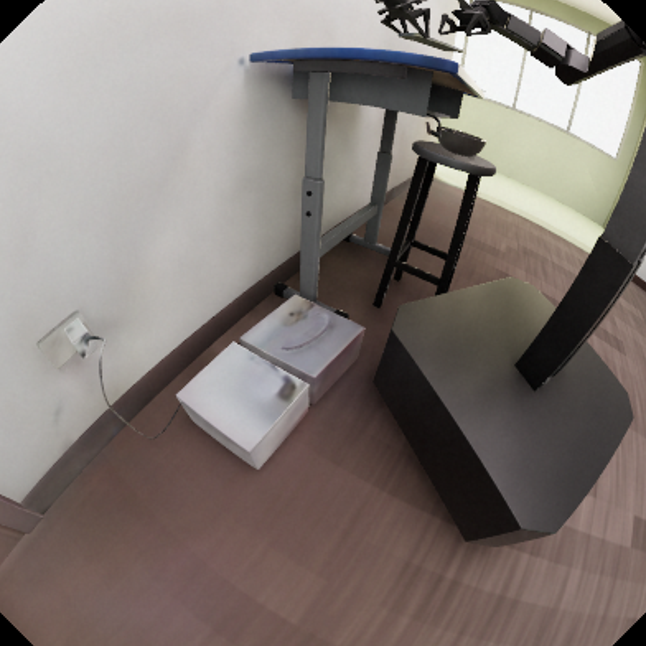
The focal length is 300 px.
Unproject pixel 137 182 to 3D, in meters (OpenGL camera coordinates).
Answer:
(-0.361, 0.277, -0.455)

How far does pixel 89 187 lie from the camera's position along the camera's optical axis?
371mm

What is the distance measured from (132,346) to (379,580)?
2.573 ft

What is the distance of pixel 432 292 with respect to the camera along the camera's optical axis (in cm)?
114.1

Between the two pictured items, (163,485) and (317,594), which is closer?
(317,594)

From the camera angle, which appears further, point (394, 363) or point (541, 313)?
point (541, 313)

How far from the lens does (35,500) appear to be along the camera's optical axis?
396 mm

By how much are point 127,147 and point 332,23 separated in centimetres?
75.8

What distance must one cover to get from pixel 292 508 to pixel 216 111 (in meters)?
0.909

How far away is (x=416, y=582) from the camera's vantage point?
1.478ft

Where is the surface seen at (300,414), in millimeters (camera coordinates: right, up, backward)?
(-55, -226, -708)

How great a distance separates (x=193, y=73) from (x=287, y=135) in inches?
14.93

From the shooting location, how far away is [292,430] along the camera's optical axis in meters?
0.712

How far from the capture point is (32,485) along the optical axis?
395 mm

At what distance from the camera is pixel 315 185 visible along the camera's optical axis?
695mm

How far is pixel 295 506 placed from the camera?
0.577m

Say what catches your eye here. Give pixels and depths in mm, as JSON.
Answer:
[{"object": "bowl", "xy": [462, 142], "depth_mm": 599}, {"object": "wall socket", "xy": [73, 335], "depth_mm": 414}, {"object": "stool", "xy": [421, 147], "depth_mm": 649}, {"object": "white box", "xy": [274, 407], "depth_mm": 611}]

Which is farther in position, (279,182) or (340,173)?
(340,173)
